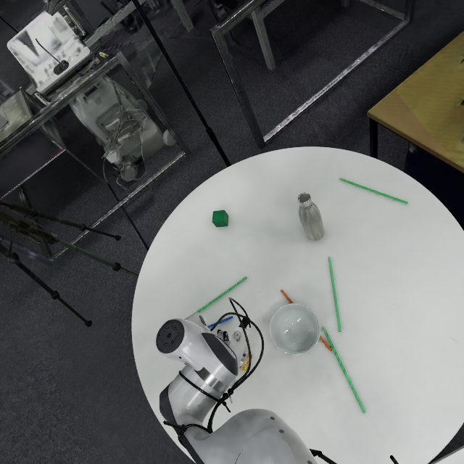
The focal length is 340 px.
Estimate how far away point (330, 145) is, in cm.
224.2
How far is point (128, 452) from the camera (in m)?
1.849
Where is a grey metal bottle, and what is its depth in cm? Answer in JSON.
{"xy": [309, 224], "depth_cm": 109.6}
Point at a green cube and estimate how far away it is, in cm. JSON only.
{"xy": [220, 221], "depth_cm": 133.0}
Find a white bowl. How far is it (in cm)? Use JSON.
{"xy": [288, 326], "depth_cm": 111.6}
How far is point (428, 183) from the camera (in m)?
1.665
